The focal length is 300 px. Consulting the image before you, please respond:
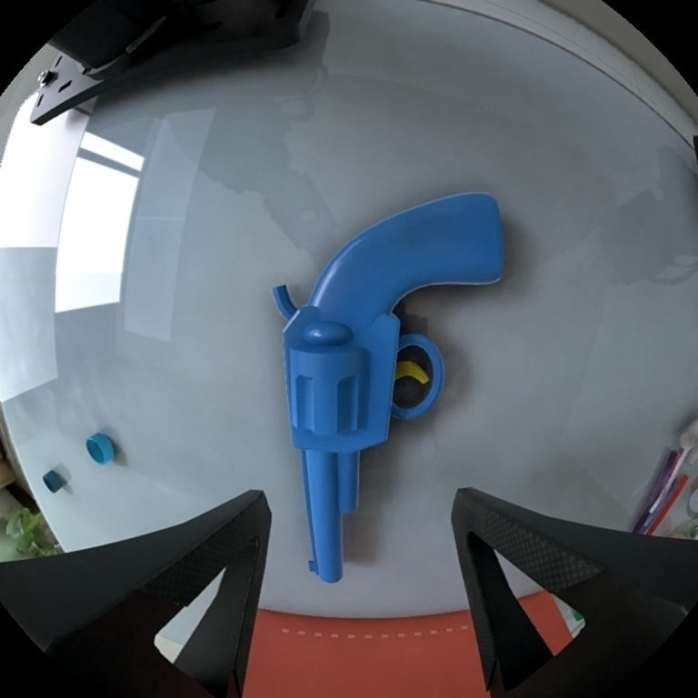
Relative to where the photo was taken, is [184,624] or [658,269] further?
[184,624]

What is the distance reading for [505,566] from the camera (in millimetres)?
155

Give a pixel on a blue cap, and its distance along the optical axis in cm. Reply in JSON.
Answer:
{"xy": [97, 441], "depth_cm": 13.2}

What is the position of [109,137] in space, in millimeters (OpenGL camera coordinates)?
(-137, 121, -99)

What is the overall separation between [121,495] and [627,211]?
0.372m

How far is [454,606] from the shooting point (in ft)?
0.553

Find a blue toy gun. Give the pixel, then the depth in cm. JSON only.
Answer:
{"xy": [350, 380], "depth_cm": 10.0}

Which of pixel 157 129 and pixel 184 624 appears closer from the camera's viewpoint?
pixel 157 129

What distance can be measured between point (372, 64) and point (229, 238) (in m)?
0.106

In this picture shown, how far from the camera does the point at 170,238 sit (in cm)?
11.3

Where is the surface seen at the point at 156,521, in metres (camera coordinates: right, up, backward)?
(-0.137, -0.123, -0.155)

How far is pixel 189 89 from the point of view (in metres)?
0.094

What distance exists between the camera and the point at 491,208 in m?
0.085

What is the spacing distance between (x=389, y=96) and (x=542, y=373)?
5.72 inches

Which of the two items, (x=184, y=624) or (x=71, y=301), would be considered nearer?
(x=71, y=301)

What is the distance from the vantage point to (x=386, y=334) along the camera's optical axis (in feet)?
0.324

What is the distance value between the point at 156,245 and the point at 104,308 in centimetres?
5.1

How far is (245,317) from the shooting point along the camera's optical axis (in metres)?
0.121

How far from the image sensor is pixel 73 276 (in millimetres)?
118
